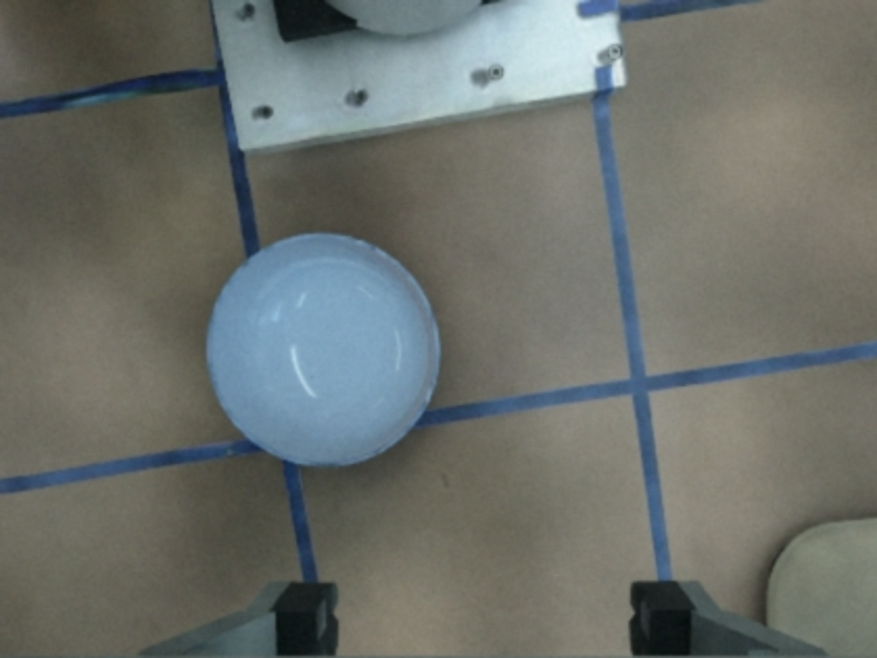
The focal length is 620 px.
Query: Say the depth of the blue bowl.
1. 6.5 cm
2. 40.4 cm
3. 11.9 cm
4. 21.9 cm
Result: 2
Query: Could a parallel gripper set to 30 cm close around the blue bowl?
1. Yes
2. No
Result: 1
